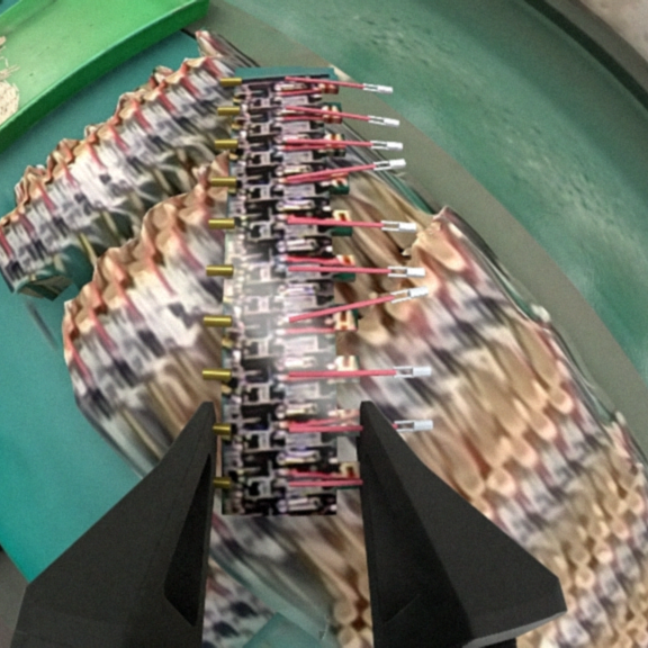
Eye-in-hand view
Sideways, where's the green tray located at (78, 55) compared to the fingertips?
Left by 15.1 cm.
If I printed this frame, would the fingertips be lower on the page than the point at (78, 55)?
Yes.
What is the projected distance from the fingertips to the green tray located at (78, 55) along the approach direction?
23.1 cm.
